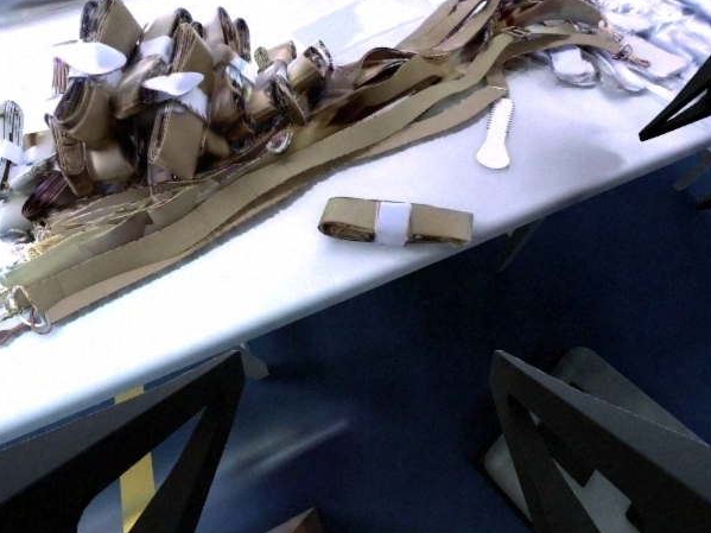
Q1. Fingertip proximity: the beige strap near (228, 202) or the folded beige strap near (446, 223)?
A) the beige strap
B) the folded beige strap
A1. B) the folded beige strap

Q2. left or right to line up w/ the spot at pixel (279, 152)?
A) left
B) right
A2. A) left

Q3. in gripper-cam coordinates, is the spot at pixel (61, 126) an up move or a down move?
A) down
B) up
A3. B) up

